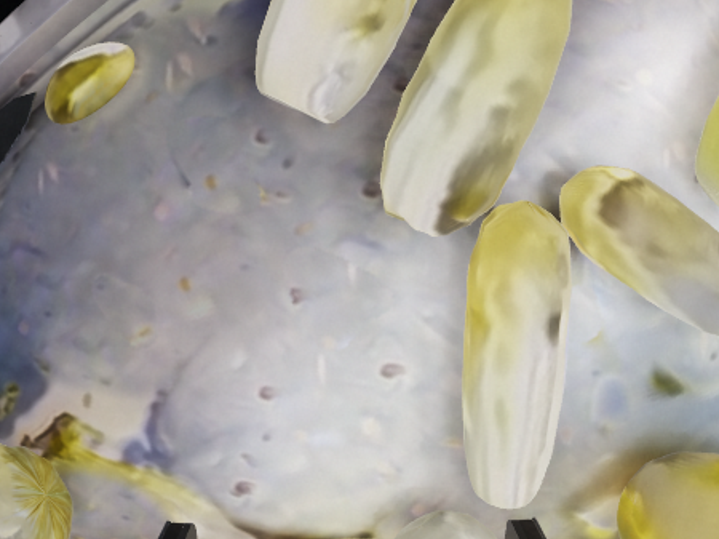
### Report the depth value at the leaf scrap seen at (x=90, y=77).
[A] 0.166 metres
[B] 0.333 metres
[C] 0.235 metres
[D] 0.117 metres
C

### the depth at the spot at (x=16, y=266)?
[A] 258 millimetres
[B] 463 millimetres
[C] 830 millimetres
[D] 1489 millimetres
A

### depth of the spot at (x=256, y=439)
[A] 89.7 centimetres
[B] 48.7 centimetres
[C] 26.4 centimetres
C

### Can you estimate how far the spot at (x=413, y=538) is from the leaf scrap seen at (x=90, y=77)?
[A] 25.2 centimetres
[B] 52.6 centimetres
A

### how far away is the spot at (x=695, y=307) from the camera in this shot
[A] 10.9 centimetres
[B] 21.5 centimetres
B

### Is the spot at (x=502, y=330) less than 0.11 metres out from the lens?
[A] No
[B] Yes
A

